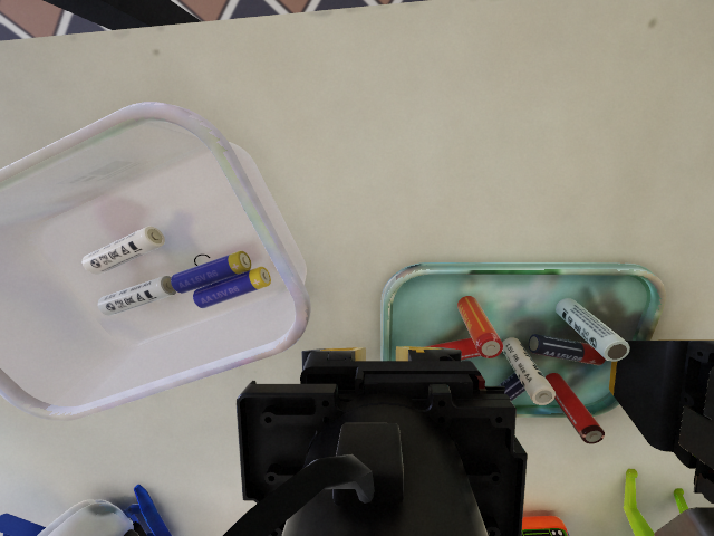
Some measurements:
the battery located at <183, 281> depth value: 0.192 m
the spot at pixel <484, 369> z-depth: 0.214 m
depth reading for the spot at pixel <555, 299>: 0.189 m
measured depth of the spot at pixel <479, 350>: 0.153 m
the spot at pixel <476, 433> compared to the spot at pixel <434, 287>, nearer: The spot at pixel <476, 433>
